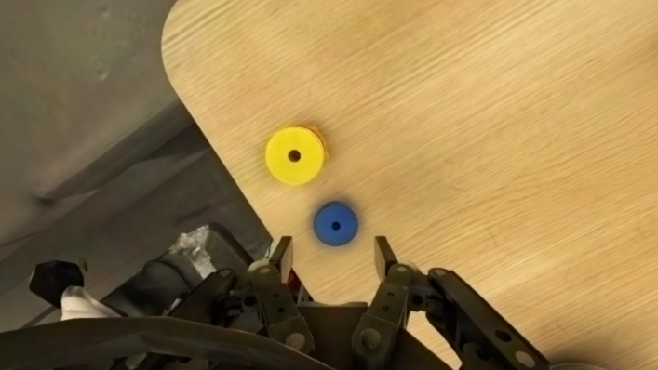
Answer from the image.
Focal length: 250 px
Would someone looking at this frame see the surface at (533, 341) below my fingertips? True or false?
True
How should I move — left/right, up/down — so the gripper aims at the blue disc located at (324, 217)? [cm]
Left: 0.8 centimeters; up: 1.3 centimeters
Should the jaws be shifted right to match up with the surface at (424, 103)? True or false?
True
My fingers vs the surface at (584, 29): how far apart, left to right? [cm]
Right: 19.1 centimeters
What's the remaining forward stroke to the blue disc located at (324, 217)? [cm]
2.2 centimeters
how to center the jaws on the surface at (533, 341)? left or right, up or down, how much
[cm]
Right: 18.9 centimeters; down: 11.7 centimeters
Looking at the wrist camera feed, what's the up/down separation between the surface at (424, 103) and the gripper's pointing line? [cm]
Up: 10.3 centimeters
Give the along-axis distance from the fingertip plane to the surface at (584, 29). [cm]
3.5 centimeters
